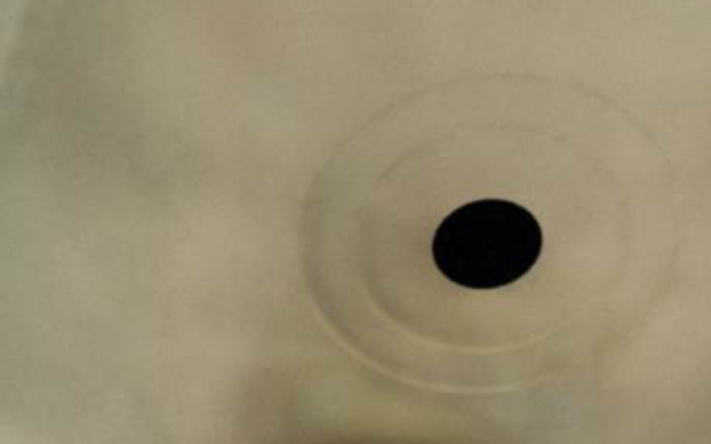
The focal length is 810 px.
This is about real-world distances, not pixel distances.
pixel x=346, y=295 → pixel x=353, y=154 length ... 2.7 cm
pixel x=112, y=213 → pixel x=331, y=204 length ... 3.5 cm
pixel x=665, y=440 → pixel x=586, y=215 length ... 5.3 cm
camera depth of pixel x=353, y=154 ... 12.6 cm
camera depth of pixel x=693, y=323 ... 14.0 cm
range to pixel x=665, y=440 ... 15.4 cm
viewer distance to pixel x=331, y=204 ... 13.1 cm
